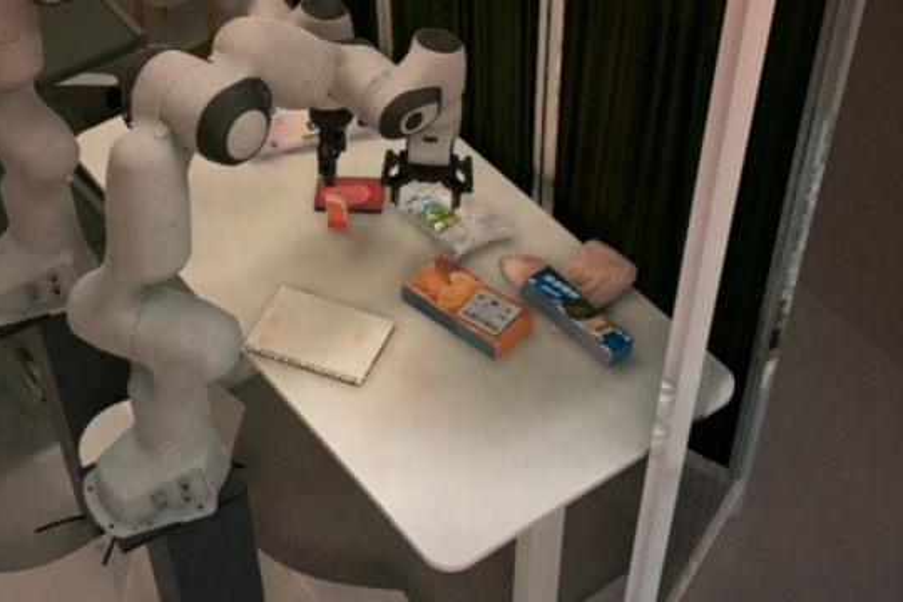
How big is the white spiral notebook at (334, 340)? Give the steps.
Actual size ≈ 21.3 cm
Edge pixels: (262, 317), (379, 355)
Size in pixels = √((379 − 262)² + (355 − 317)²) = 123 px
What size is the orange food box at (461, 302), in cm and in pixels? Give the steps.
Actual size ≈ 21.3 cm
Edge pixels: (414, 272), (518, 339)
Size in pixels = √((518 − 414)² + (339 − 272)²) = 124 px
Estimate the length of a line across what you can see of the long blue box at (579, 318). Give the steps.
Actual size ≈ 21.1 cm
Edge pixels: (530, 277), (625, 356)
Size in pixels = √((625 − 530)² + (356 − 277)²) = 124 px
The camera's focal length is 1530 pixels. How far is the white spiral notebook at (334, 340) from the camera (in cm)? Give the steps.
Distance = focal length × actual size / size in pixels = 1530 × 21.3 / 123 = 265.0 cm
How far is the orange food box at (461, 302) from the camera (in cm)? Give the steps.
Distance = focal length × actual size / size in pixels = 1530 × 21.3 / 124 = 262.8 cm
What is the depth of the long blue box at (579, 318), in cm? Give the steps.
Distance = focal length × actual size / size in pixels = 1530 × 21.1 / 124 = 260.3 cm
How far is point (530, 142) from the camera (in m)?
2.845
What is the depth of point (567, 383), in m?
2.447
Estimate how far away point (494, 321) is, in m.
2.492
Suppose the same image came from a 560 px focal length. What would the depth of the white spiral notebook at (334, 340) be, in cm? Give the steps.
Distance = focal length × actual size / size in pixels = 560 × 21.3 / 123 = 97.0 cm
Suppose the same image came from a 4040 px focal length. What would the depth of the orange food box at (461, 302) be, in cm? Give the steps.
Distance = focal length × actual size / size in pixels = 4040 × 21.3 / 124 = 694.0 cm
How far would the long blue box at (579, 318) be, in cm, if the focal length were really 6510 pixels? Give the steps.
Distance = focal length × actual size / size in pixels = 6510 × 21.1 / 124 = 1107.8 cm
